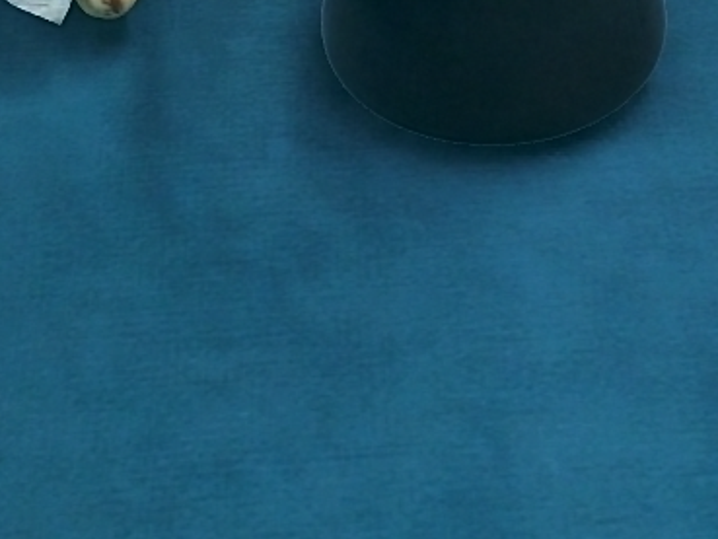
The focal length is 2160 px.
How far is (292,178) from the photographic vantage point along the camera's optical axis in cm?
57.1

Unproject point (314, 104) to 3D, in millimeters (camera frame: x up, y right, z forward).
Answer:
(45, -12, 591)

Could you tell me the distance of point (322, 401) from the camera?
0.515 metres

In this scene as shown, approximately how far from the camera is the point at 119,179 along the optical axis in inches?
22.60

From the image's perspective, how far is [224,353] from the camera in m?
0.528

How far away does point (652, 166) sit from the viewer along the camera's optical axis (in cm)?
56.6

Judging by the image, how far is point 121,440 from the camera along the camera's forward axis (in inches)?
20.09

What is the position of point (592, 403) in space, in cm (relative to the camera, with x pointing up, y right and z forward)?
(-3.2, 5.5, 50.9)

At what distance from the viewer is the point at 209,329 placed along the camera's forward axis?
0.534m

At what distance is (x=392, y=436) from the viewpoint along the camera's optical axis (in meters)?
0.506

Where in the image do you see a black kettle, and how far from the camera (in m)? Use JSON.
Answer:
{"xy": [403, 49], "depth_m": 0.558}

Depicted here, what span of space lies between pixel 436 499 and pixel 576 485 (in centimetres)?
3.2
